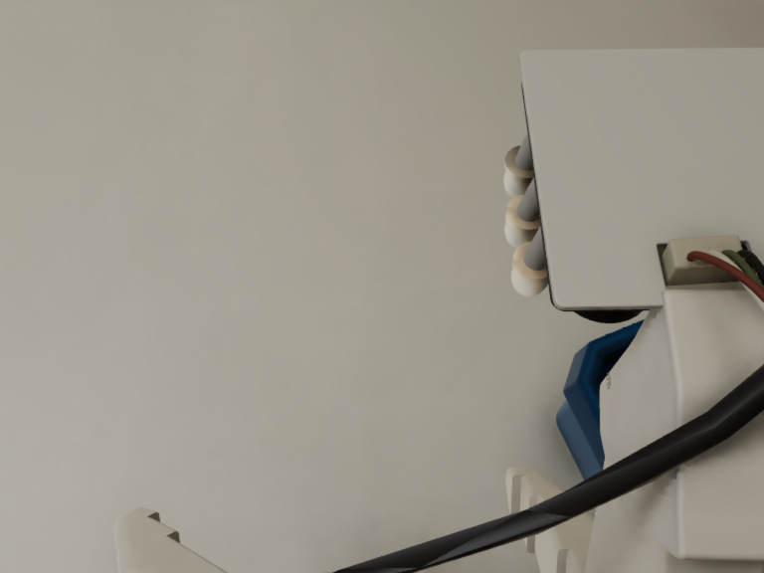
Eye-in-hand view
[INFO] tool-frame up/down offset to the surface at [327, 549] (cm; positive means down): 5.4
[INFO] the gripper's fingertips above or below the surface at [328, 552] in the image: above
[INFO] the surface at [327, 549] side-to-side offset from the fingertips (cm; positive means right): -2.9
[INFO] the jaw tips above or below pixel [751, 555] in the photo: above
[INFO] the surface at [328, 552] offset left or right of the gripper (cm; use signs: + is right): -2.9
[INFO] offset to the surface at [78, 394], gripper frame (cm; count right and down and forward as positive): [-10.9, 1.3, 6.9]
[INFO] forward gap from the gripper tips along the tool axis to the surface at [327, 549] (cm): 4.6
